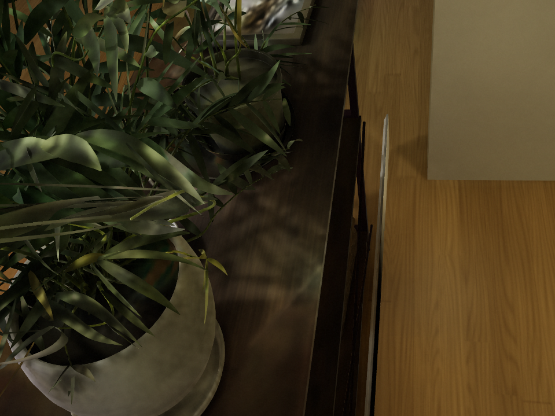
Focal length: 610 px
Q: Please determine how far apart the surface at (300,324) and the green plant at (139,301) are.
A. 122mm
B. 194mm
A: B.
Q: Please determine how far apart the surface at (258,365) and the surface at (463,64) are.
A. 365mm
B. 623mm
C. 1061mm
A: C.
Q: Please determine how far apart the surface at (249,238) and the surface at (473,351) are.
A. 1516mm
B. 884mm
A: B.
Q: Please determine how far apart the surface at (536,328) and the surface at (19,191) are.
A. 182mm
B. 694mm
C. 355mm
D. 1357mm
A: D.
